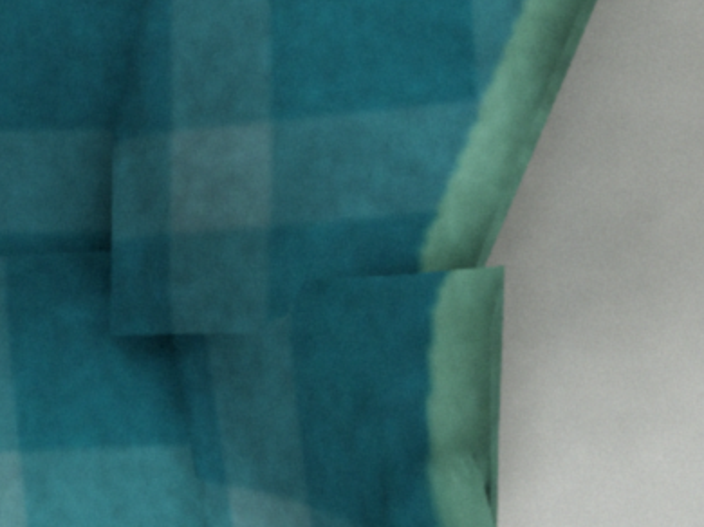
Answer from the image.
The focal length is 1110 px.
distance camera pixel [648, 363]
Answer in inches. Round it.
7 in
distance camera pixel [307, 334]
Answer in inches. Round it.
5 in
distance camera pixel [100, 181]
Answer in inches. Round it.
6 in
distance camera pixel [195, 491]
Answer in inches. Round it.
6 in
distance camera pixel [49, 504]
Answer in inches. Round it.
6 in
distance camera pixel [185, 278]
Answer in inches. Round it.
5 in
